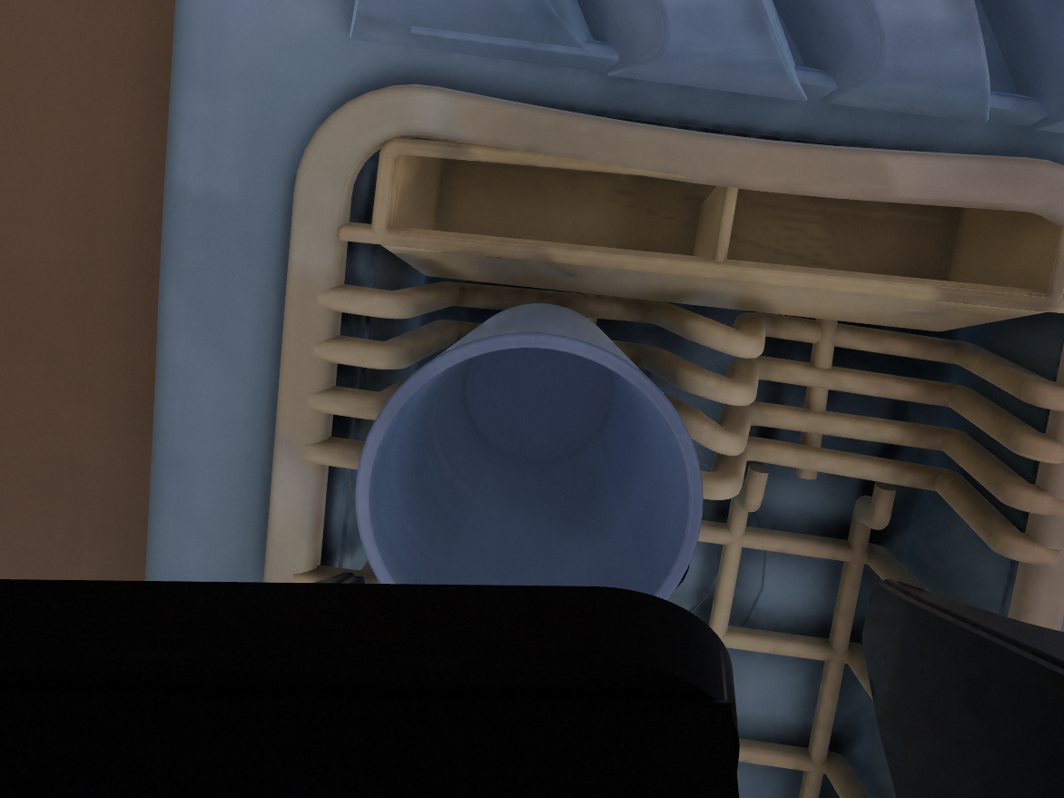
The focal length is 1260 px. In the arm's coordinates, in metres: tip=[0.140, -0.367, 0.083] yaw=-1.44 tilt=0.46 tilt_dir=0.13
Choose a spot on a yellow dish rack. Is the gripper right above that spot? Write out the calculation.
Yellow dish rack: pixel (595, 216)
Going straight down, the gripper lands at: (614, 456)
Error right in the image ≈ -0.004 m
Error up in the image ≈ 0.041 m
Image right, in the arm's axes = (cos(yaw), sin(yaw)) = (cos(-1.44), sin(-1.44)) = (0.130, -0.991)
Image up, in the arm's axes = (-sin(yaw), cos(yaw)) = (0.991, 0.130)
Move = error right × image right + error up × image up = -0.004 × (0.130, -0.991) + 0.041 × (0.991, 0.130) = (0.040, 0.009) m
Goal = tip + move = (0.140, -0.367) + (0.040, 0.009) = (0.180, -0.358) m
Length of the move = √(0.040² + 0.009²) = 0.041 m
Lined up (within 0.02 m)? 0.041 ≥ 0.02, so no
